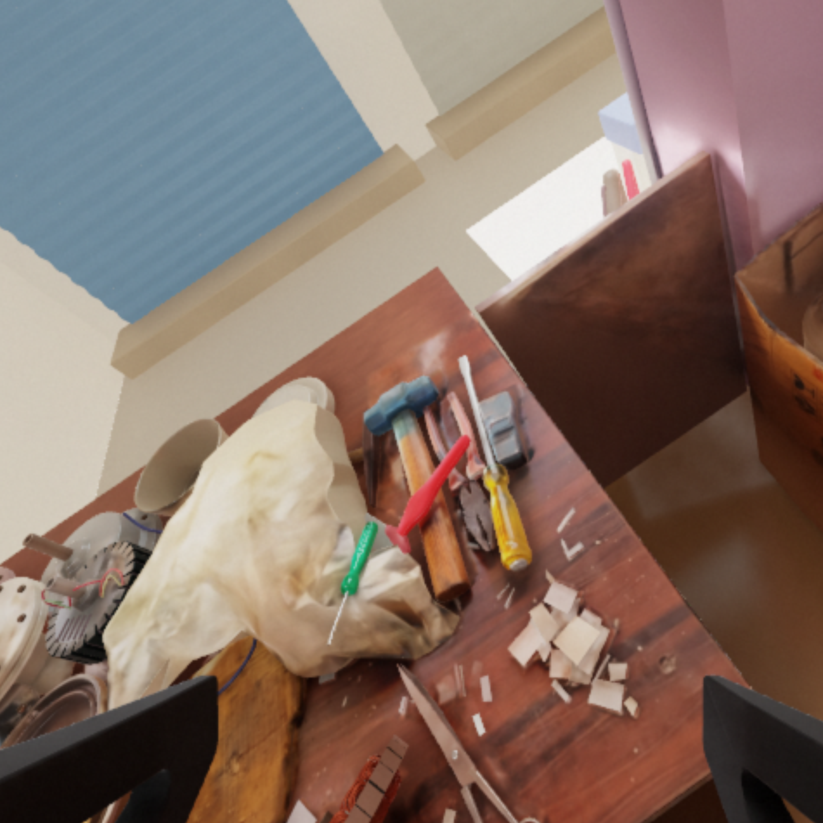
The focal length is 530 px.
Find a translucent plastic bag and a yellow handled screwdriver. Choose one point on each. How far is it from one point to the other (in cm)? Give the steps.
Translucent plastic bag: at (194, 591), depth ~ 50.1 cm
Yellow handled screwdriver: at (510, 524), depth ~ 50.1 cm
Offset in the image plane ~ 30.6 cm
Depth offset = 50.1 - 50.1 = 0.0 cm
Total distance = sqrt(offset in the image plane**2 + depth offset**2) = sqrt(30.6**2 + 0.0**2) = 30.6 cm
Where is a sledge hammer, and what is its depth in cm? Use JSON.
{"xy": [402, 418], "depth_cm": 65.2}
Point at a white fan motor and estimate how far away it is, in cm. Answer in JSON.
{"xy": [11, 655], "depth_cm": 57.9}
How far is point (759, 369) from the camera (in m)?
0.952
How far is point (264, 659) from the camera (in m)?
0.539
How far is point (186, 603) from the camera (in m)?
0.500
